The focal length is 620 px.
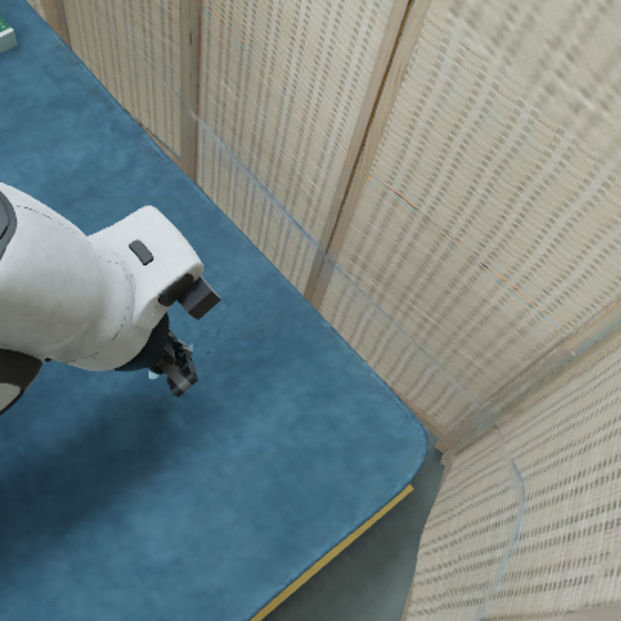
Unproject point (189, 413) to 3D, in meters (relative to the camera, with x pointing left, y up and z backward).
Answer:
(0.140, -0.120, -0.701)

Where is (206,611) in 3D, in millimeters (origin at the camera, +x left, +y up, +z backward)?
(107, -309, -597)

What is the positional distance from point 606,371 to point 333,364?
0.42 m

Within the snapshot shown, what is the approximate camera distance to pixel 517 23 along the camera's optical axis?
0.80m

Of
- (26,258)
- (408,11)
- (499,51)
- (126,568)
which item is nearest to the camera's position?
(26,258)

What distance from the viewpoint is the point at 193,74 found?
1.43 meters

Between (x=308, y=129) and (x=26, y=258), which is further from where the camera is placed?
(x=308, y=129)

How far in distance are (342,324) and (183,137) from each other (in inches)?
24.39

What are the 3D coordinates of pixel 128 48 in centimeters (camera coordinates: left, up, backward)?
(44.6, 61.8, -160.6)

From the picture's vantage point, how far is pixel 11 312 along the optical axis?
333 mm

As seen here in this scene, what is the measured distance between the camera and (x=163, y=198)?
84.3cm

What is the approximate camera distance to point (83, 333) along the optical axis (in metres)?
0.40

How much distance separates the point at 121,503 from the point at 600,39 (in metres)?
0.72

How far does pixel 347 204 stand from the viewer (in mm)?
1197

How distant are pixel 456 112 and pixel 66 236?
69.2 cm

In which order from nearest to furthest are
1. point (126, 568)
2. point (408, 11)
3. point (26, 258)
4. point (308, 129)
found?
point (26, 258) < point (126, 568) < point (408, 11) < point (308, 129)

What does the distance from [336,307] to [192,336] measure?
714 mm

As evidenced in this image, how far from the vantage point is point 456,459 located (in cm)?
143.8

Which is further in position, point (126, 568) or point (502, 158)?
point (502, 158)

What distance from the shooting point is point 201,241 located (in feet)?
2.69

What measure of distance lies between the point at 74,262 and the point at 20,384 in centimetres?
8.7

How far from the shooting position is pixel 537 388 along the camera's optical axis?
113.7cm
